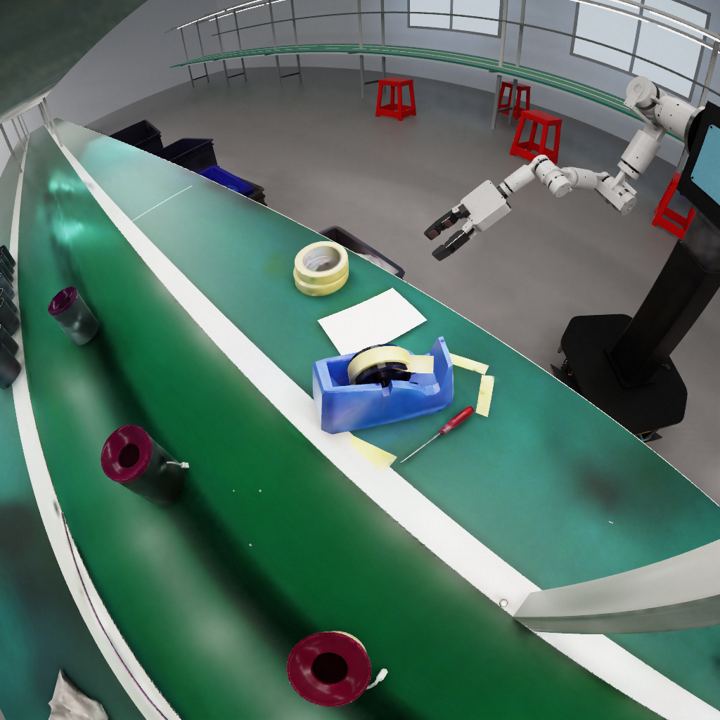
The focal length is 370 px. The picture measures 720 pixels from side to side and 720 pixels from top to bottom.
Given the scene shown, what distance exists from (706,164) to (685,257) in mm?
270

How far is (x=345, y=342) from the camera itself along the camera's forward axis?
1.946ft

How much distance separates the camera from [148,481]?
0.382 meters

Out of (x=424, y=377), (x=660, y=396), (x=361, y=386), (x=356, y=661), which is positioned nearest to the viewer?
(x=356, y=661)

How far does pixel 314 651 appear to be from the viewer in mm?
266

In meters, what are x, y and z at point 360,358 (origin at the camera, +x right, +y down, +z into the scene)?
(0.000, -0.001, 0.443)

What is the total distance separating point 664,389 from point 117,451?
61.66 inches

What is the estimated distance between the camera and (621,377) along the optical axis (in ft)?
3.502

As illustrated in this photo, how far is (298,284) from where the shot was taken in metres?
0.663

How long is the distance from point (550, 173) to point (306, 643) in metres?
1.172

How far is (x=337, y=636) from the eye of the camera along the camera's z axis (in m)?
0.269

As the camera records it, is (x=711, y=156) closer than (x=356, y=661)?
No

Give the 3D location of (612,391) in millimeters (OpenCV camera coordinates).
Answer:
(854, 106, 1053)

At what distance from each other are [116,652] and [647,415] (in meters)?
1.474

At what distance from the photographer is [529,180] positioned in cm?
94.7

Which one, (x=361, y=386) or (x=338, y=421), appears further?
(x=338, y=421)

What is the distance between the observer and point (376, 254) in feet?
4.351
